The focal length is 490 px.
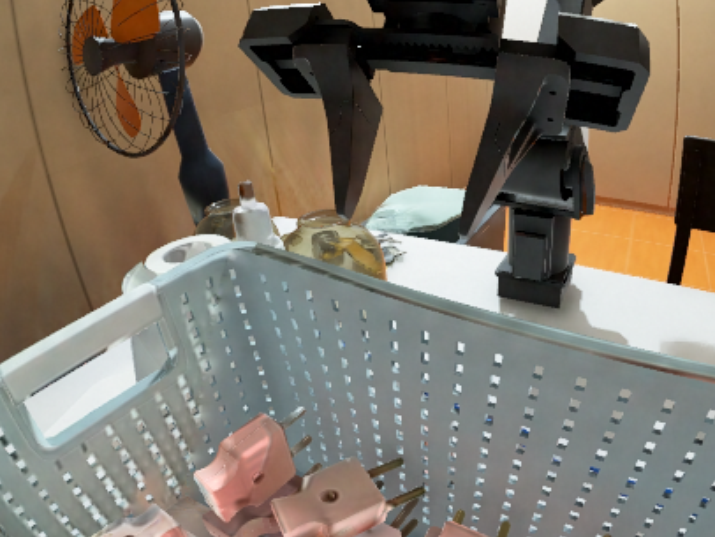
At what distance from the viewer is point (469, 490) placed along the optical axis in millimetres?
186

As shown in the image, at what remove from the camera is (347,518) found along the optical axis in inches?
6.71

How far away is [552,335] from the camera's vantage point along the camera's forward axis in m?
0.14

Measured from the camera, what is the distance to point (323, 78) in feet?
0.67

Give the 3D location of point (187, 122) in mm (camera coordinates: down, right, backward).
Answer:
(-252, -290, -775)

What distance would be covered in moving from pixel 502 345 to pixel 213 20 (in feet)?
3.95

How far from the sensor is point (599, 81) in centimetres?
18.2

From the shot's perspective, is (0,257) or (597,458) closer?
(597,458)

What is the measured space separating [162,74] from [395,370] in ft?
2.40

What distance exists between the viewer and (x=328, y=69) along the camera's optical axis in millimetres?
202

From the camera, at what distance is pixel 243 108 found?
1231 mm

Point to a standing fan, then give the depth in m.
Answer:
[155, 39], 0.701 m

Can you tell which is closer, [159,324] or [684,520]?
[684,520]

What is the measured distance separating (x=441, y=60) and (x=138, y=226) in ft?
3.20

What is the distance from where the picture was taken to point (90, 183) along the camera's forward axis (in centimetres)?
90.1

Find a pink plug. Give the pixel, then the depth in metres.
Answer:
(242, 485), 0.184 metres

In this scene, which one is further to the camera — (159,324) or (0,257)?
(0,257)

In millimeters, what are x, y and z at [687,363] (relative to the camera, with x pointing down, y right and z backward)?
(27, 98, -119)

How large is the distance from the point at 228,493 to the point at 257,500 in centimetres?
2.0
